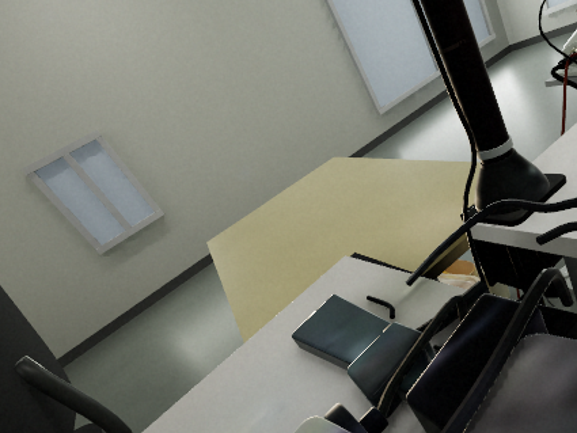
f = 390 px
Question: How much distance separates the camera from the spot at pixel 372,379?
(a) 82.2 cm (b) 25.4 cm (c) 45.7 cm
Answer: b

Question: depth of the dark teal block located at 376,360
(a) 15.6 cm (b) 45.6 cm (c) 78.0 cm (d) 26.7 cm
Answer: d

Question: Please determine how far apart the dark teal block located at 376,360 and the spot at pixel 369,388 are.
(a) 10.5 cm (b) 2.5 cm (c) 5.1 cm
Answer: b

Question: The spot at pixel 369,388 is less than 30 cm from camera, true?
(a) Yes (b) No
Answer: a

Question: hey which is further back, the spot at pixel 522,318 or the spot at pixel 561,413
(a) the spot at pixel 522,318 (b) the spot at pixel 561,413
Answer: a

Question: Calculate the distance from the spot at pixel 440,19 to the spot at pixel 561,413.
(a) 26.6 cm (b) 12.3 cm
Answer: a

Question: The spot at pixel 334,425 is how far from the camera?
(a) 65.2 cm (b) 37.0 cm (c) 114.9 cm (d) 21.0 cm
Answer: d

